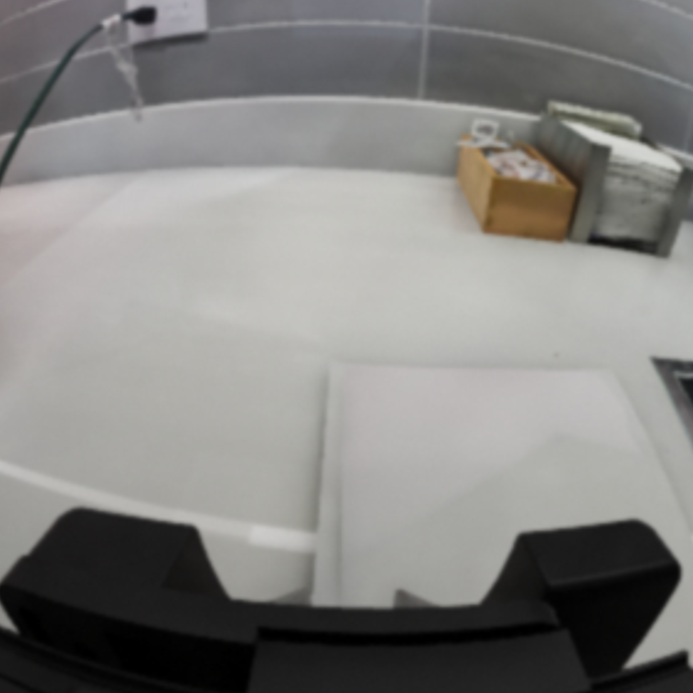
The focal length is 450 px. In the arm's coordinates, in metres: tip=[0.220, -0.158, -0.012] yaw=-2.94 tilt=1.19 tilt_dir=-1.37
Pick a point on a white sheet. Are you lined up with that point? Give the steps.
White sheet: at (328, 598)
Where the gripper would land if it went straight down: (351, 609)
Error right in the image: about -0.009 m
Error up in the image: about 0.004 m
Image right, in the arm's axes = (cos(yaw), sin(yaw)) = (cos(-2.94), sin(-2.94)) = (-0.980, -0.200)
Image up, in the arm's axes = (-sin(yaw), cos(yaw)) = (0.200, -0.980)
Move = error right * image right + error up * image up = -0.009 * (-0.980, -0.200) + 0.004 * (0.200, -0.980) = (0.010, -0.002) m
New position = tip + move = (0.220, -0.158) + (0.010, -0.002) = (0.230, -0.160) m
Distance to move = sqrt(0.010^2 + (-0.002)^2) = 0.010 m
Lined up (within 0.02 m)? 0.010 < 0.02, so yes
